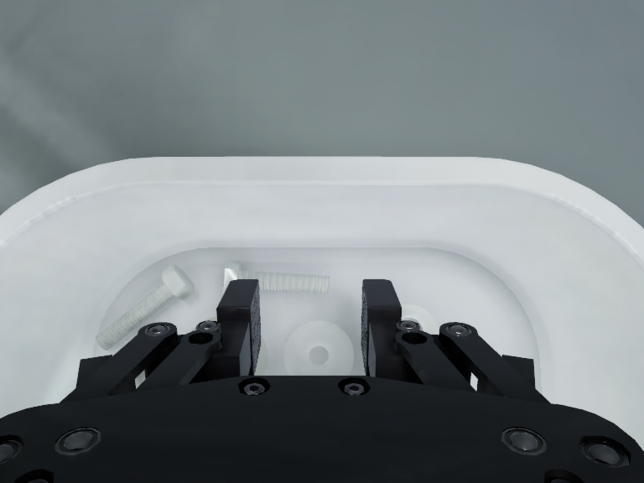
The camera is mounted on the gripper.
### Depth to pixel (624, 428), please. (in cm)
13.3cm

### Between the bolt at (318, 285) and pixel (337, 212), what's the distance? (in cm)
3.6cm

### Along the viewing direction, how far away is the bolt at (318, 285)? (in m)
0.167m

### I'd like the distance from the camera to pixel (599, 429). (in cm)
7.7cm

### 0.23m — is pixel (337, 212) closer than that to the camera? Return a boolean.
true

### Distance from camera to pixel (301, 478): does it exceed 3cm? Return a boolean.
true

